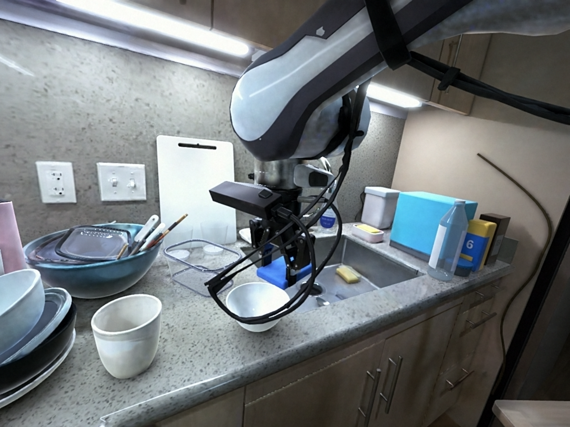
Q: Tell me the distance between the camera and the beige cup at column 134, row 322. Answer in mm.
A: Around 416 millimetres
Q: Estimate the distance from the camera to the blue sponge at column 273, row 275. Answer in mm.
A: Around 438 millimetres
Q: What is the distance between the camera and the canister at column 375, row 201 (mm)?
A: Around 1262 millimetres
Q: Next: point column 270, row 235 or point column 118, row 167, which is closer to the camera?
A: Point column 270, row 235
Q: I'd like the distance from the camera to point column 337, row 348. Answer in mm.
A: Around 553 millimetres
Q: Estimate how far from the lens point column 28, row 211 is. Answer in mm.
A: Around 672 millimetres
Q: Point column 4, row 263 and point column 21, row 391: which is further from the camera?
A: Point column 4, row 263
